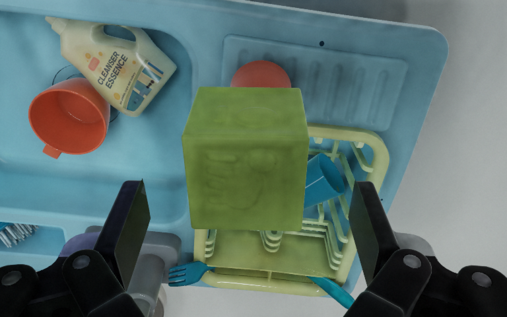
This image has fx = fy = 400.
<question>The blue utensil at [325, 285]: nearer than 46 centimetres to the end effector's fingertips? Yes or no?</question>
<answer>Yes.</answer>
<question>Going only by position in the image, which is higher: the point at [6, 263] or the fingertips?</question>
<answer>The fingertips.</answer>
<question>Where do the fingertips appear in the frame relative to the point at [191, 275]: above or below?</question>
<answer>Above.</answer>
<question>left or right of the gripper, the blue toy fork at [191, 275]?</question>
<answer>Left.</answer>
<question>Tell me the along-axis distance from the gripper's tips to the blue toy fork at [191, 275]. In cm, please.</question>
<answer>9.4 centimetres.</answer>
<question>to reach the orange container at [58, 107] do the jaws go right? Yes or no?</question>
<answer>No.</answer>
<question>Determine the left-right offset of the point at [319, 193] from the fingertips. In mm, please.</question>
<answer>58 millimetres to the right.</answer>
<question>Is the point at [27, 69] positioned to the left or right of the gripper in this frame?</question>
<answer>Left.</answer>
